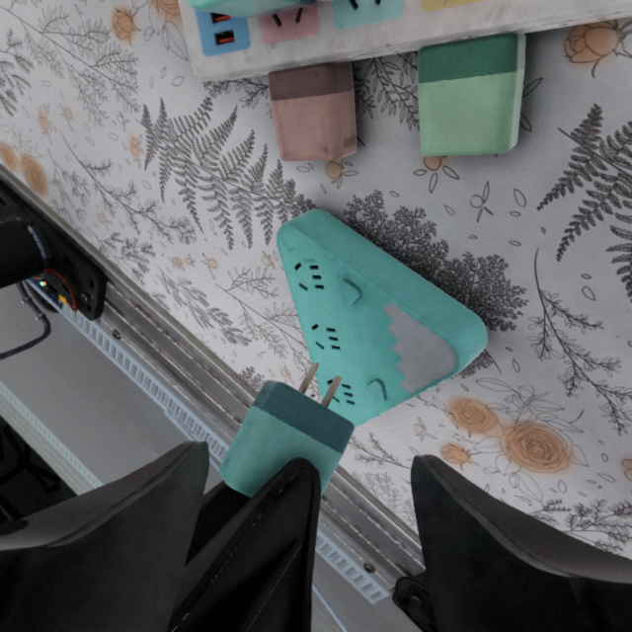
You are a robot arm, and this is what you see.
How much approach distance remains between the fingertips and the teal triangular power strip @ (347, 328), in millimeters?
129

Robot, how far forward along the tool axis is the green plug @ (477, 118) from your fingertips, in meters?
0.127

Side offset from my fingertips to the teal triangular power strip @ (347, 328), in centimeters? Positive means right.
+1.7

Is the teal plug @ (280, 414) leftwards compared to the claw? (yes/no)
yes

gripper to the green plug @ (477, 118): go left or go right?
right

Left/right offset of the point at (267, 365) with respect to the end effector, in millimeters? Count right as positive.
-46

